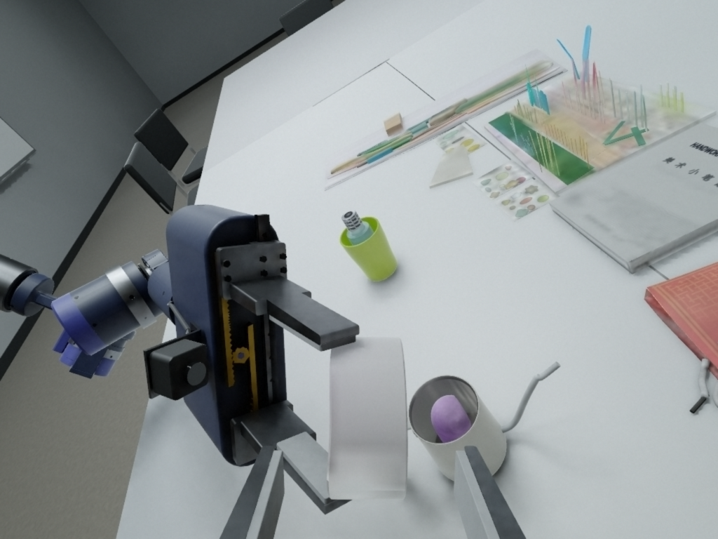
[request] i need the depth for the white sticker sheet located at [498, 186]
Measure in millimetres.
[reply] Roughly 747 millimetres.
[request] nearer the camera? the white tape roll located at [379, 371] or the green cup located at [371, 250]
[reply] The white tape roll.
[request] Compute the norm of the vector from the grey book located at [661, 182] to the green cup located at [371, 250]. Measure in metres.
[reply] Roughly 0.408 metres.
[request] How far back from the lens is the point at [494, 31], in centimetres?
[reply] Roughly 127.4 centimetres.
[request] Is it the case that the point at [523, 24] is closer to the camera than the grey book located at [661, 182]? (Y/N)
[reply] N.
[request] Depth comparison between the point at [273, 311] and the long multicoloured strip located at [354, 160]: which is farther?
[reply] The long multicoloured strip located at [354, 160].
